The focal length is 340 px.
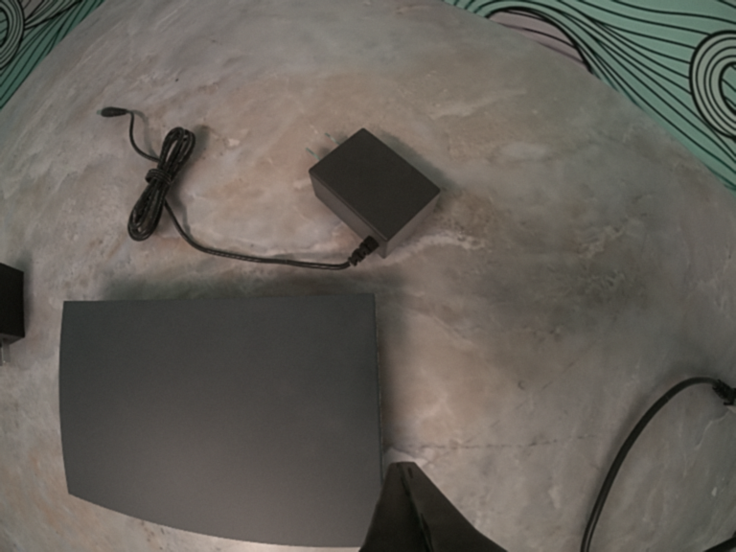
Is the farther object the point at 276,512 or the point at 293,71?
the point at 293,71

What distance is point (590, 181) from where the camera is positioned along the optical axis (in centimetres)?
17.5

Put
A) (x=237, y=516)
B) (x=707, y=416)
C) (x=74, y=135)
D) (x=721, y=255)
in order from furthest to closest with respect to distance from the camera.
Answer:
(x=74, y=135) → (x=721, y=255) → (x=707, y=416) → (x=237, y=516)

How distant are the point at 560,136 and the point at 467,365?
0.507ft

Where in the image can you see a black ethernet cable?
(720, 391)

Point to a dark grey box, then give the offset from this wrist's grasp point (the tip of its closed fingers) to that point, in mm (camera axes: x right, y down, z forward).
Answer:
(265, 433), offset (-46, 7, 43)

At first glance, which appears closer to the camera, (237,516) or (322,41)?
(237,516)

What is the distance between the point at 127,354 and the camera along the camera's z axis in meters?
0.120

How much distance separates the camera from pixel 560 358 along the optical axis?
0.148 m

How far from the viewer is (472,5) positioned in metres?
0.235

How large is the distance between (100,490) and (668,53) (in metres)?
0.466

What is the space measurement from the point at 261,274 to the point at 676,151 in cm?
31.9

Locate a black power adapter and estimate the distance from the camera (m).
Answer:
(366, 207), 0.140 m

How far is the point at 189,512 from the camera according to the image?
104mm

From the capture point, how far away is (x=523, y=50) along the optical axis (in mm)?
205

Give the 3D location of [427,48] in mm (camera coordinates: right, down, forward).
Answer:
(42, -158, 201)

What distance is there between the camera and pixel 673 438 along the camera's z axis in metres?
0.133

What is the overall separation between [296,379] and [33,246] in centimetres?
22.6

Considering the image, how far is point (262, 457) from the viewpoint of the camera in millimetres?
112

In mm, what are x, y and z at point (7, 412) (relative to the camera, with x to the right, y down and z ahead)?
(-254, 96, 131)
